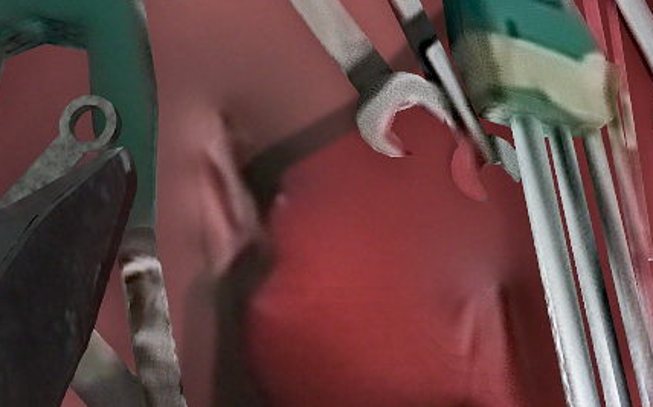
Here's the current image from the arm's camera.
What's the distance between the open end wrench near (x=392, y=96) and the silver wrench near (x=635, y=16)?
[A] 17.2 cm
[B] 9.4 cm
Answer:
B
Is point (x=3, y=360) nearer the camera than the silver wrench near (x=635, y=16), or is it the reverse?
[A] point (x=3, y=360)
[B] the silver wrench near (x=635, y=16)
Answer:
A
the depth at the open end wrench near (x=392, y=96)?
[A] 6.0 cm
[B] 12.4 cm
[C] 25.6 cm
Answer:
C
